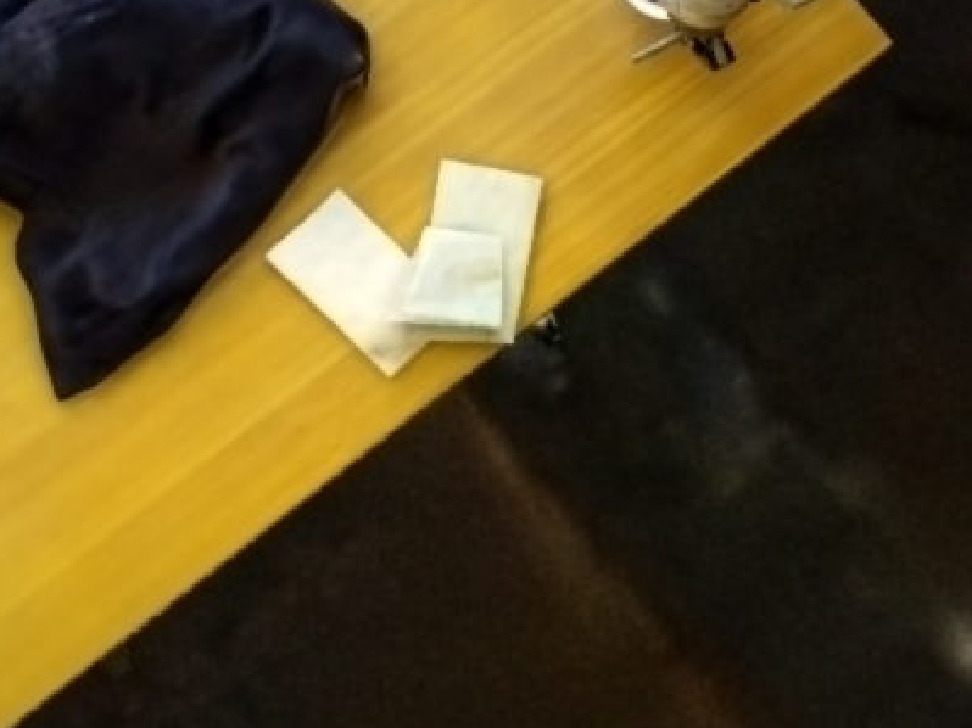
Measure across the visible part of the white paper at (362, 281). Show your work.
Real size ≈ 19.6 cm
Edge pixels: (302, 221), (426, 345)
Apparent size = √((426 - 302)² + (345 - 221)²) = 175 px
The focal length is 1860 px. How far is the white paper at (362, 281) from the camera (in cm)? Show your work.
Depth = focal length × real size / apparent size = 1860 × 19.6 / 175 = 208.3 cm
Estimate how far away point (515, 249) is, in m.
2.071
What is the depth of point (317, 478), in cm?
202.6
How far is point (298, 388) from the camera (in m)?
2.044
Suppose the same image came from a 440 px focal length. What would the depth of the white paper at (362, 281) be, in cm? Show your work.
Depth = focal length × real size / apparent size = 440 × 19.6 / 175 = 49.3 cm
